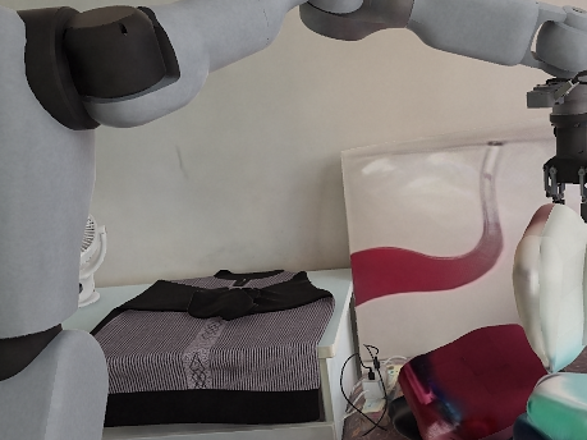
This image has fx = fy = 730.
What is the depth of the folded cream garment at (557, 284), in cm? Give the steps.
True size ≈ 27.3 cm
Opposite edges: (546, 370), (568, 207)
Apparent size = √((568 − 546)² + (370 − 207)²) = 164 px
Distance = focal length × true size ÷ apparent size = 730 × 27.3 ÷ 164 = 121.5 cm
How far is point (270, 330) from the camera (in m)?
1.403
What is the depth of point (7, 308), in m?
0.861
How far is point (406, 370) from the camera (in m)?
1.437
